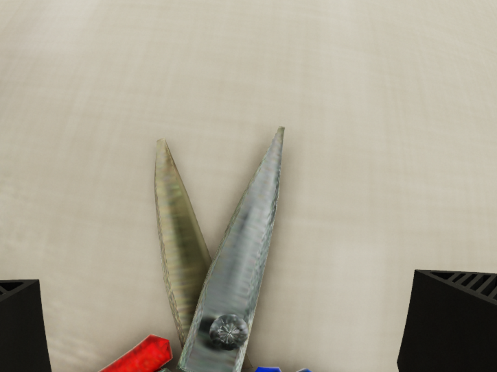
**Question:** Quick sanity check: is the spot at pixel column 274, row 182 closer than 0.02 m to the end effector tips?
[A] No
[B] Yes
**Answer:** A

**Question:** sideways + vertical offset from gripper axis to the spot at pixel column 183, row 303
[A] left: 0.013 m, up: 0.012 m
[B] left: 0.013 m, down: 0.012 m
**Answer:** B

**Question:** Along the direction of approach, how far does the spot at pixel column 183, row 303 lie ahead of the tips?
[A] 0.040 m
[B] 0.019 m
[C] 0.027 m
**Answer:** A

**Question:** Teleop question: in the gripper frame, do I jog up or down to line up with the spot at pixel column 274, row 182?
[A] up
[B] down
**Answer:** A

